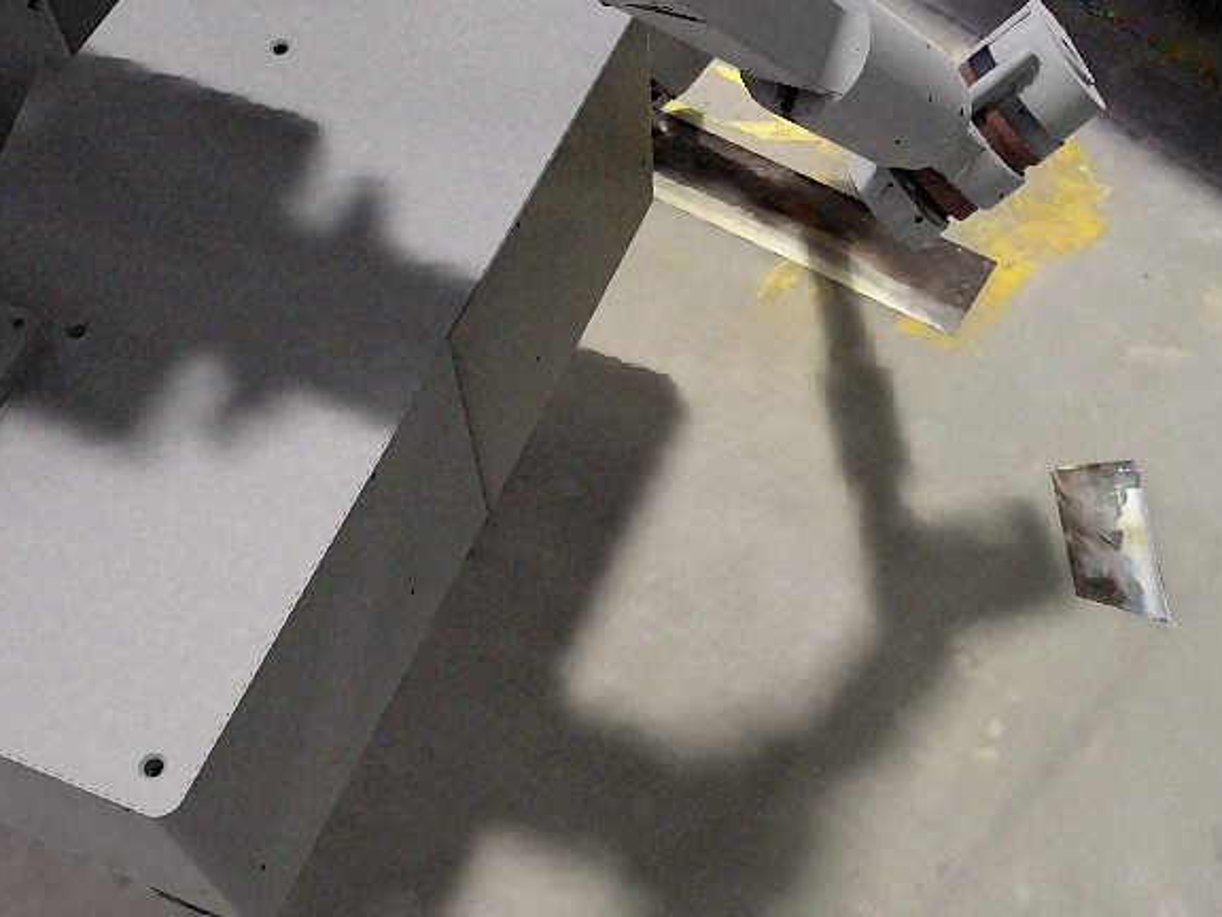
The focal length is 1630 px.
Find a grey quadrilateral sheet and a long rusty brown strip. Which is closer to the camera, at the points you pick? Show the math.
Grey quadrilateral sheet: pixel (1102, 569), depth: about 123.6 cm
Long rusty brown strip: pixel (826, 238), depth: about 139.5 cm
Comparison: 123.6 < 139.5
Closer to the camera: grey quadrilateral sheet
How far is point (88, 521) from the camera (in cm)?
80.4
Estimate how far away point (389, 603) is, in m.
0.907
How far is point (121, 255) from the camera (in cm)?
88.7
